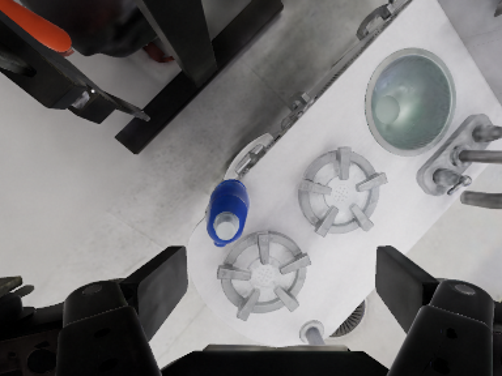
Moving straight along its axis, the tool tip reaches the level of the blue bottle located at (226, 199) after 139 millimeters.
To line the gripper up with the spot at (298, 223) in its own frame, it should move 23 millimeters to the right and 50 millimeters down.
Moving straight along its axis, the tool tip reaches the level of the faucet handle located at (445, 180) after 260 millimeters.
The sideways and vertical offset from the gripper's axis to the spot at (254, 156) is 50 millimeters to the left and 56 millimeters up.
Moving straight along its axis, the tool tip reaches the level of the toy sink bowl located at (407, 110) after 344 millimeters.
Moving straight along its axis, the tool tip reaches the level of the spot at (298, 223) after 253 millimeters.
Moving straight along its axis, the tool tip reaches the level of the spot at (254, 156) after 287 millimeters.
